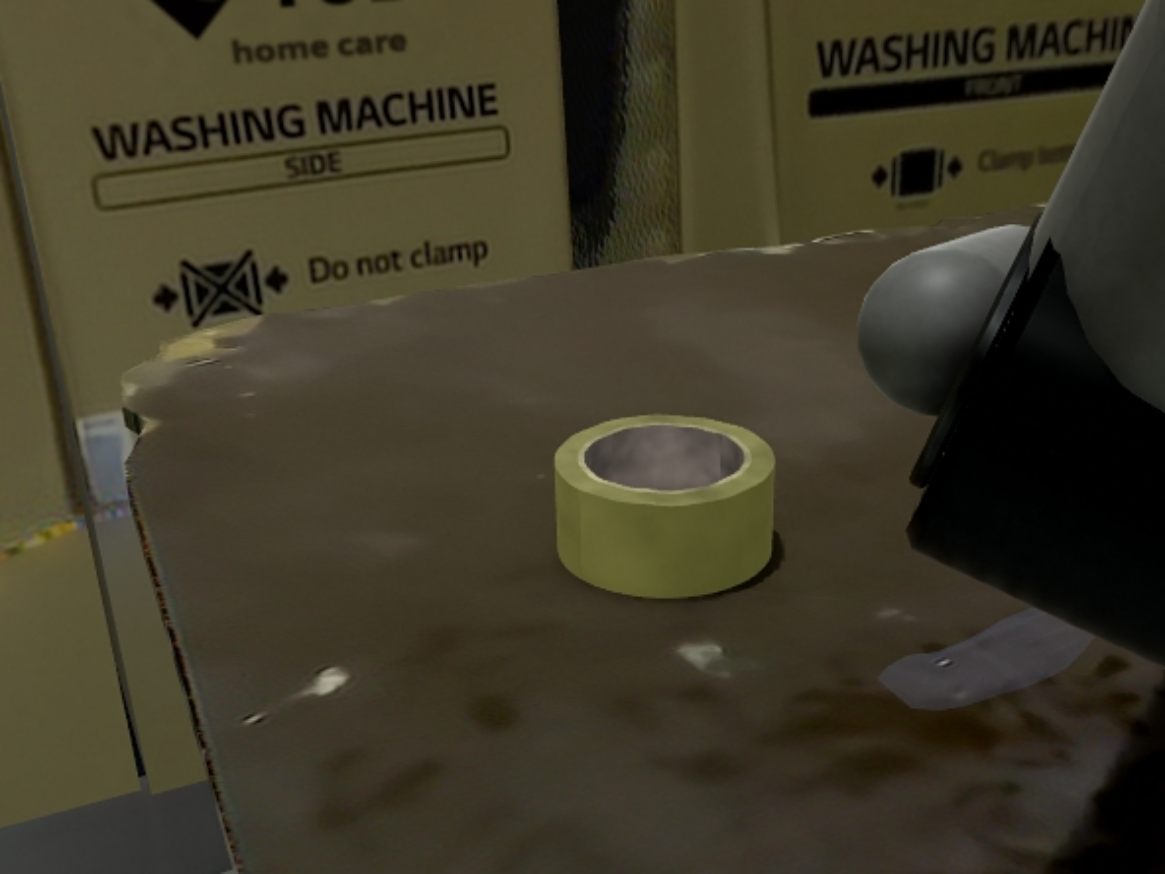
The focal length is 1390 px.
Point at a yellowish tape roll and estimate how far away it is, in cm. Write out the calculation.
Position in the image: (675, 499)
Opposite edges: (556, 506), (772, 506)
Span in the image = 772 - 556 = 216 px
Real span: about 9.8 cm
Depth = focal length * real span / span in the image = 1390 * 9.8 / 216 = 63.1 cm
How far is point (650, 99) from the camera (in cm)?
150.2
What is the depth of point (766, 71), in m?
1.49
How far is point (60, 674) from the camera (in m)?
1.37
